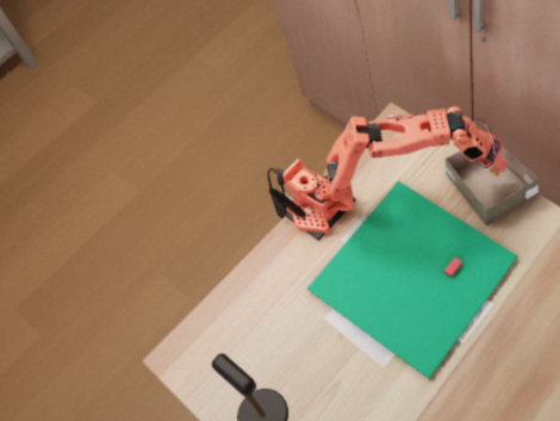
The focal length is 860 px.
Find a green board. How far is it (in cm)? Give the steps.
Location: (375, 276)
Edges: (355, 231), (474, 318)
Apparent span = √((474 - 355)² + (318 - 231)²) = 147 px
Actual span ≈ 25.3 cm
Distance = focal length · actual span / apparent span = 860 · 25.3 / 147 = 148.0 cm
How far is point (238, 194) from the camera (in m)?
2.44
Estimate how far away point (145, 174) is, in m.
2.51
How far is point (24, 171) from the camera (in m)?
2.56
